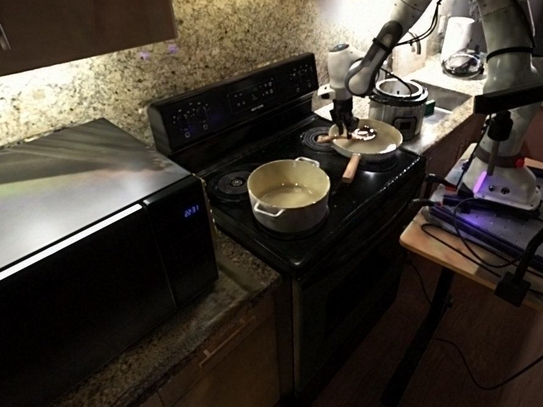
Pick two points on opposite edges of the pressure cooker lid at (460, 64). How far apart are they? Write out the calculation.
True size ≈ 24.9 cm
Edges: (442, 64), (483, 64)
Apparent size = 483 - 442 = 41 px
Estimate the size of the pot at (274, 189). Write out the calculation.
True size ≈ 24.4 cm
Edges: (251, 203), (329, 187)
Apparent size = sqrt((329 - 251)^2 + (203 - 187)^2) = 80 px
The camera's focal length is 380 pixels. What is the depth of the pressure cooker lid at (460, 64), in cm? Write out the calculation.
Distance = focal length * true size / apparent size = 380 * 24.9 / 41 = 230.8 cm
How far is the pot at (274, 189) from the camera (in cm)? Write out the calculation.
Distance = focal length * true size / apparent size = 380 * 24.4 / 80 = 115.9 cm
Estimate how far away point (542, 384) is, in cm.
165.5
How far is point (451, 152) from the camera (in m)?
2.064
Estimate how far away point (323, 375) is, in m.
1.508
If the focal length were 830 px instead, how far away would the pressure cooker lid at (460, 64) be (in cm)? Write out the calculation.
Distance = focal length * true size / apparent size = 830 * 24.9 / 41 = 504.1 cm
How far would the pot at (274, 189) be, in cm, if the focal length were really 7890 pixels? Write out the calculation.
Distance = focal length * true size / apparent size = 7890 * 24.4 / 80 = 2406.4 cm
